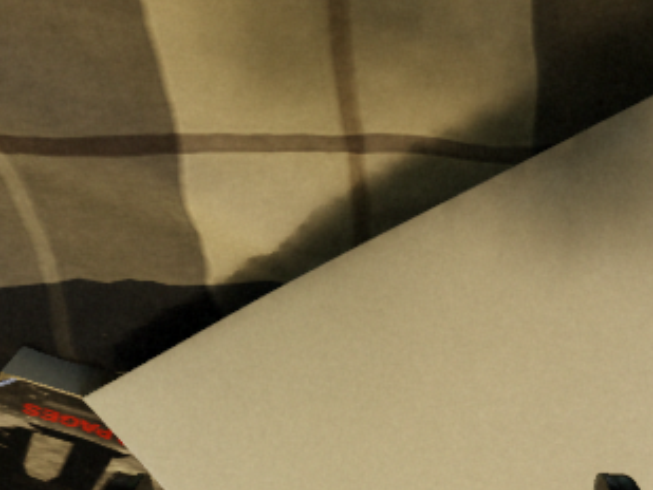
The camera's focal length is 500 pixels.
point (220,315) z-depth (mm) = 278
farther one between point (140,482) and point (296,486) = point (296,486)
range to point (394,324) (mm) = 186
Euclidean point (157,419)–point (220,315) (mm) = 51
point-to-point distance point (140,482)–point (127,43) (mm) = 167
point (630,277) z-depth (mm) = 141
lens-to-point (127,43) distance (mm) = 206
